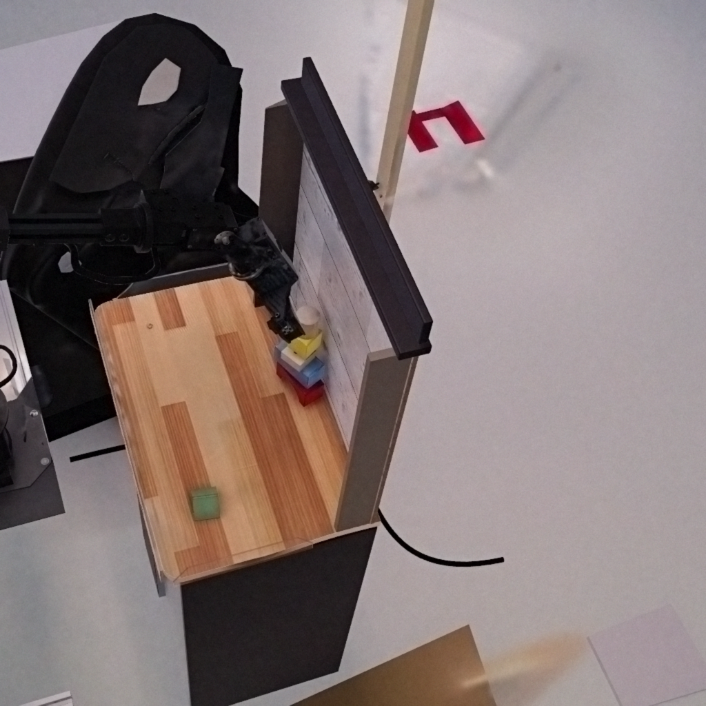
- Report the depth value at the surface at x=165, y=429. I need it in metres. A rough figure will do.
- Approximately 1.3 m.
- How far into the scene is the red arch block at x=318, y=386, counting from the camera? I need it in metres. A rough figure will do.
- Approximately 1.3 m.
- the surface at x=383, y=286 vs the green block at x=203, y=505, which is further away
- The green block at x=203, y=505.
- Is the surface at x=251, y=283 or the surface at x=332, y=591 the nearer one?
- The surface at x=251, y=283.
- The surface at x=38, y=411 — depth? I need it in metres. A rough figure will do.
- Approximately 1.3 m.
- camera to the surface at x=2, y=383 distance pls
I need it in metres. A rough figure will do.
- Approximately 1.2 m.
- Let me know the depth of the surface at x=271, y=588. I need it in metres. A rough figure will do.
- Approximately 1.3 m.
